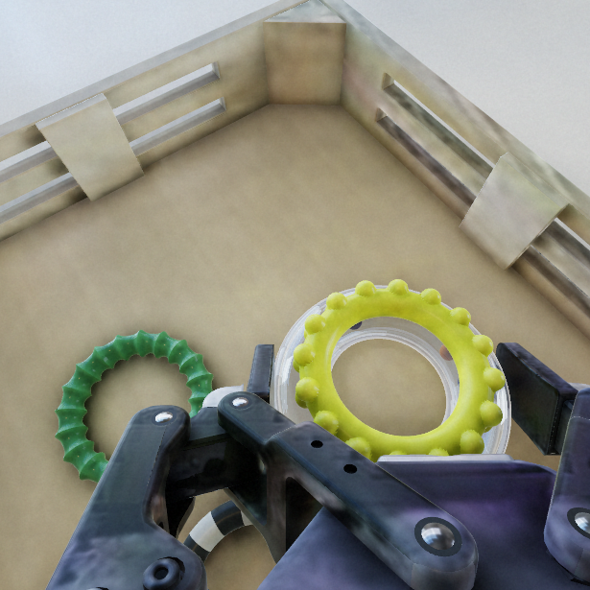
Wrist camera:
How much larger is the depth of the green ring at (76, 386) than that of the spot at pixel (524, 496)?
It's 90 mm farther away.

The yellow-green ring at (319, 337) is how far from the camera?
I'd estimate 140 mm.

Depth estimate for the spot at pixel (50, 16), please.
It's about 295 mm away.

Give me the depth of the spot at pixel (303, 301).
The camera is 197 mm from the spot at pixel (303, 301).

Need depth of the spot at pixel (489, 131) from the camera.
About 173 mm from the camera.

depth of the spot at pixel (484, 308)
Roughly 194 mm from the viewpoint.

